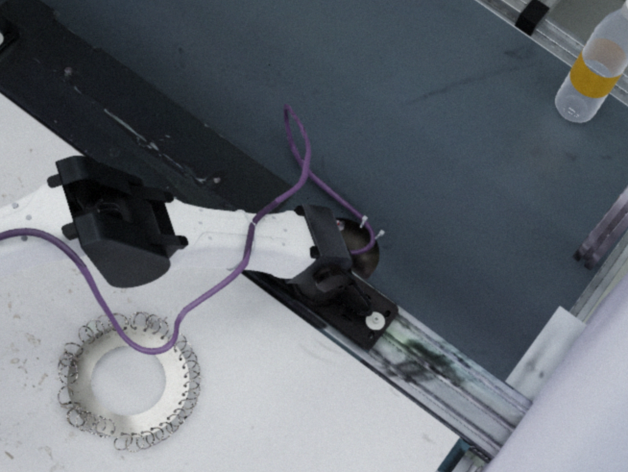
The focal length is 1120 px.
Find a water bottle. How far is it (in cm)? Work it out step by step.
Pixel: (590, 66)
Edge pixels: (584, 45), (624, 70)
Apparent span = sqrt((624 - 584)**2 + (70 - 45)**2) = 47 px
True span ~ 5.9 cm
Distance = focal length * true span / apparent span = 1120 * 5.9 / 47 = 140.6 cm
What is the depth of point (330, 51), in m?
1.522
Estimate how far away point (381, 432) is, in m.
1.335
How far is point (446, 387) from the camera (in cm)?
136.8
